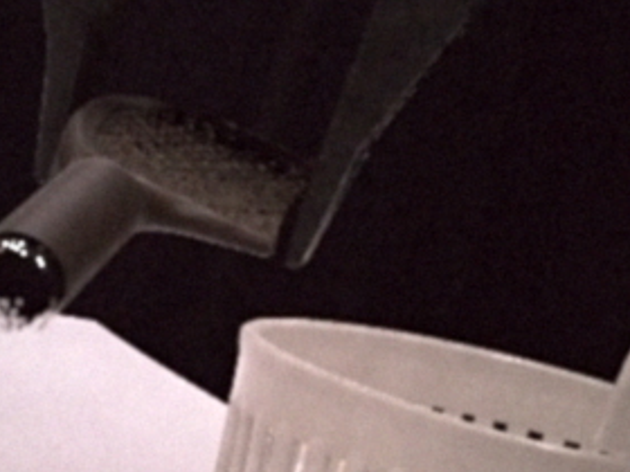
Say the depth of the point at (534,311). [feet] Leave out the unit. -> 8.3
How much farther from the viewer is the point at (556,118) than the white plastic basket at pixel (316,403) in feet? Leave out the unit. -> 6.0
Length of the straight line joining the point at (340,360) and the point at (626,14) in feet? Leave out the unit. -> 5.8
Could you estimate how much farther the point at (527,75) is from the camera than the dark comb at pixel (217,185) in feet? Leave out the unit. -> 5.6
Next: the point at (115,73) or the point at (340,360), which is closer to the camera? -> point at (340,360)
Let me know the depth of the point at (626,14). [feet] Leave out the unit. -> 8.2
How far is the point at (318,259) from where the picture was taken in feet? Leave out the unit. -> 7.9
